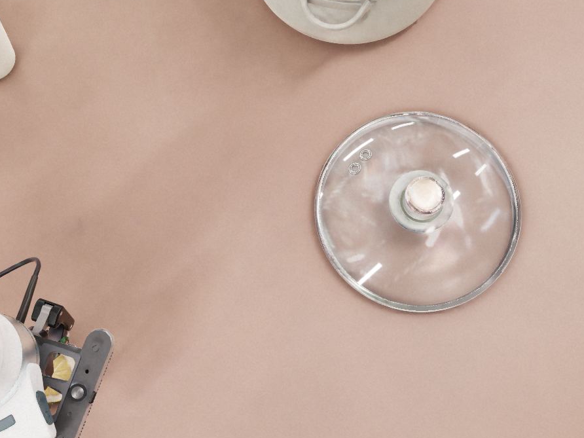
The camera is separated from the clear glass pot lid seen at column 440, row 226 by 90.7 cm.
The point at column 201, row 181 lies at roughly 97.0 cm from the camera.
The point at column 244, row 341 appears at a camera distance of 92.1 cm.
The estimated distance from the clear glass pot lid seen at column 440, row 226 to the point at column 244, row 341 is 25.7 cm.
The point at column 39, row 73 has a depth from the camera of 101.0 cm.
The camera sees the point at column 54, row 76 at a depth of 100.8 cm.
